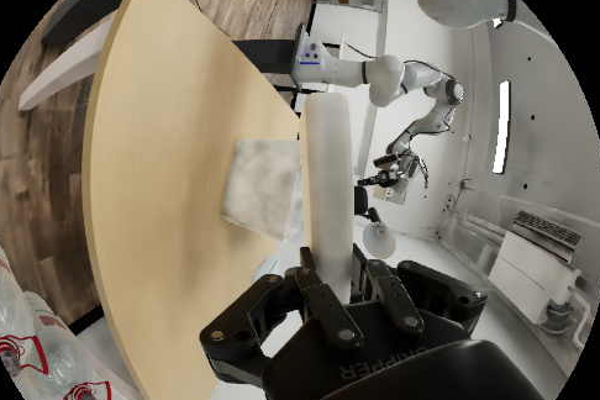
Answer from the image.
Estimate the left/right move needed to align the gripper with the rectangular bin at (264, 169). Use centimetres.

Left by 7 centimeters

Quick check: fingertips to the rectangular bin, along the approach axis, how far? Use centimetres.

30 centimeters

